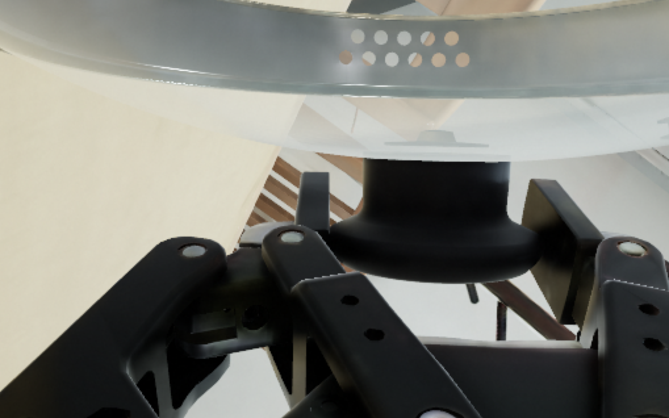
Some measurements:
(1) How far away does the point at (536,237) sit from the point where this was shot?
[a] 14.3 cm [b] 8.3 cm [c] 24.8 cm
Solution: a
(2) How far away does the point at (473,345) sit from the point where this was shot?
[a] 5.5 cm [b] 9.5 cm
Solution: b
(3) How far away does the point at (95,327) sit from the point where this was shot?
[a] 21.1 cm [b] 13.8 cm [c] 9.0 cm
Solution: c
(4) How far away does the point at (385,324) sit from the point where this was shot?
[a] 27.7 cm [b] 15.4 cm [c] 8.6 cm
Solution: c
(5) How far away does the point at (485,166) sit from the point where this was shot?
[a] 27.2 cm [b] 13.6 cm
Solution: b
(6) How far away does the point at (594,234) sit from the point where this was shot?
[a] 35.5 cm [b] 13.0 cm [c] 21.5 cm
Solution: b
